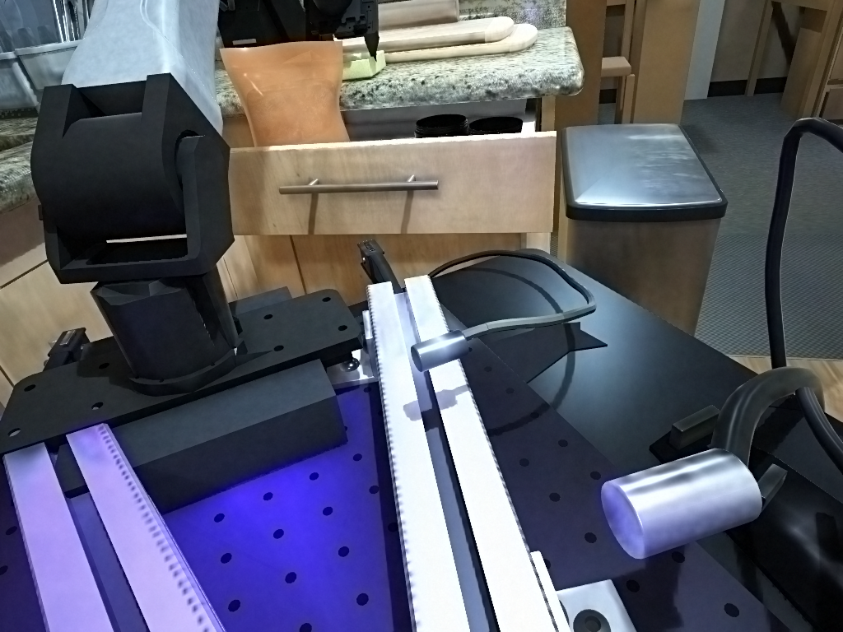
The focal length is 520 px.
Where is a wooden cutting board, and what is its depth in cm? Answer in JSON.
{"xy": [519, 44], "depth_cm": 82.6}
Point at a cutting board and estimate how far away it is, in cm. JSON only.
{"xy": [423, 37], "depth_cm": 86.0}
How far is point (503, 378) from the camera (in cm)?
33.0
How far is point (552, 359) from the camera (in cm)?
35.9
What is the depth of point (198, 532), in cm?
25.9
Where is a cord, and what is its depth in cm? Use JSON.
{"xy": [571, 316], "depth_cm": 25.6}
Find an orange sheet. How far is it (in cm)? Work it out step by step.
Position in the image: (287, 110)
Edges: (239, 98), (340, 90)
Size in pixels = √((340 − 239)² + (98 − 90)²) = 101 px
Real size ≈ 13.2 cm
Depth = focal length × real size ÷ size in pixels = 520 × 13.2 ÷ 101 = 68.0 cm
